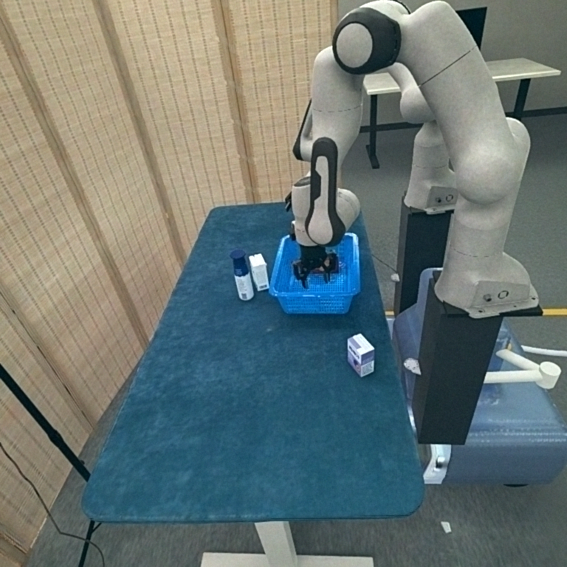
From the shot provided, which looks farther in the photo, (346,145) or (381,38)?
(346,145)

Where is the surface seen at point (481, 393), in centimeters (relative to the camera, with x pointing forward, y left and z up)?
(136.9, -69.3, -38.6)

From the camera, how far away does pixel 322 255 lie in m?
1.119

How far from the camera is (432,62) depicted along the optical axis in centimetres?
67.6

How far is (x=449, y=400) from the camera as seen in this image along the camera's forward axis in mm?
1110

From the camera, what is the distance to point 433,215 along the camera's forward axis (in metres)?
1.310

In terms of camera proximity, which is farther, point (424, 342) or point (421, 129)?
point (421, 129)

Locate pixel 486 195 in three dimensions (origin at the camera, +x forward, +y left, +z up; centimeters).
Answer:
(68.6, -35.5, 15.5)

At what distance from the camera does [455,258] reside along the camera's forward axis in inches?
34.33

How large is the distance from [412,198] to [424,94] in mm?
617

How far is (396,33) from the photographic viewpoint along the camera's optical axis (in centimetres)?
66.4

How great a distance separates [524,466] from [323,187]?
1145 mm

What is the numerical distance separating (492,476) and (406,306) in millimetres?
647

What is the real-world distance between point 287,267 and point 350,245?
23.4 centimetres

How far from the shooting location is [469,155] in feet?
2.249

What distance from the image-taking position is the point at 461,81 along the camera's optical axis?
2.209ft
